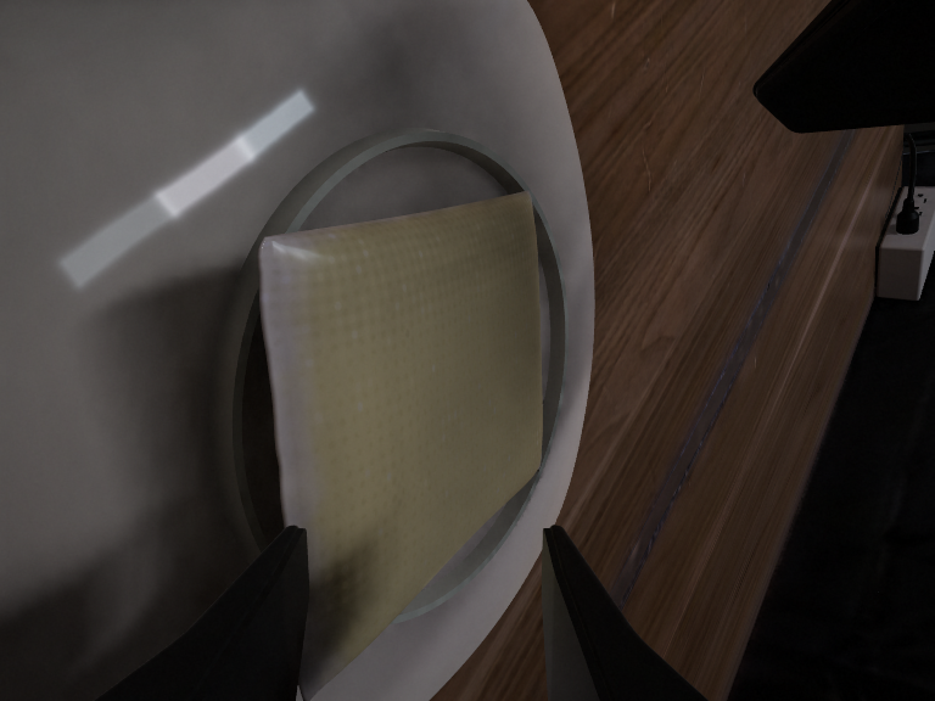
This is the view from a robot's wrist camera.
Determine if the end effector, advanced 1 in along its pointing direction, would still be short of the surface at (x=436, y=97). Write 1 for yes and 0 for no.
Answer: 1
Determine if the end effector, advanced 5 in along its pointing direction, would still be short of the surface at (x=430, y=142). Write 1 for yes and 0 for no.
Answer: 0
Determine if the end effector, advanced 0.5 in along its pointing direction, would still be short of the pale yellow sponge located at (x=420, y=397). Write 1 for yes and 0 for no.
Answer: 1
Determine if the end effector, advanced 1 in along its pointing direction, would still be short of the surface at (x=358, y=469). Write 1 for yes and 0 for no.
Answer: 0
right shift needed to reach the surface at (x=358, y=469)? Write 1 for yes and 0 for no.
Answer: 0
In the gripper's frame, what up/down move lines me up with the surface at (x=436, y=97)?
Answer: 3.1 in up
